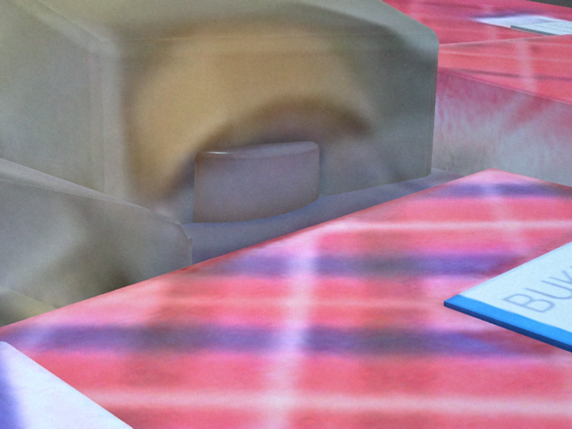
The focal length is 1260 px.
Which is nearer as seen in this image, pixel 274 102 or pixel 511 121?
pixel 274 102

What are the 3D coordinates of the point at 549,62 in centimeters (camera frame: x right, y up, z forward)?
(9.4, 5.4, 44.8)

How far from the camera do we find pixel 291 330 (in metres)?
0.250

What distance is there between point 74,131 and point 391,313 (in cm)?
10.7

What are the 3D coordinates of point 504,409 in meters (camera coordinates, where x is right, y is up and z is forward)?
(0.038, -0.033, 0.215)

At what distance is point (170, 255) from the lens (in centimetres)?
30.0

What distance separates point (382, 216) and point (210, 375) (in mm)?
104

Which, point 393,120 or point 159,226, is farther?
point 393,120

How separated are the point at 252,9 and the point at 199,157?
47 millimetres

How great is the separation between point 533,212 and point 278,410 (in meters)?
0.129

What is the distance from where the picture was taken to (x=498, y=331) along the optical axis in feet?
0.814

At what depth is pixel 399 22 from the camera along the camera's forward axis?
35.2 cm

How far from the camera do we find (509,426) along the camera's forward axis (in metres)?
0.209

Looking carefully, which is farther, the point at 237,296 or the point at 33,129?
the point at 33,129

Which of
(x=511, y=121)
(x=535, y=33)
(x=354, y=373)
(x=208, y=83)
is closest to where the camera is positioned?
(x=354, y=373)

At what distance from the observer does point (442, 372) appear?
0.755ft

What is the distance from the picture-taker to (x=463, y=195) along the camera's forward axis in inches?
13.33

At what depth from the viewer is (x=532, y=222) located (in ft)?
1.034

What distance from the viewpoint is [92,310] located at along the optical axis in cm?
26.2

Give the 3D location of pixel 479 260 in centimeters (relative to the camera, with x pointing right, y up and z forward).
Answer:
(4.4, -1.1, 28.9)

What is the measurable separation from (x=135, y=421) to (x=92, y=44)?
124mm

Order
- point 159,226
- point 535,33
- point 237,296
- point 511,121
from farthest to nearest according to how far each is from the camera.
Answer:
point 535,33
point 511,121
point 159,226
point 237,296

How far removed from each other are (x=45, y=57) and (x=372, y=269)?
0.347 ft
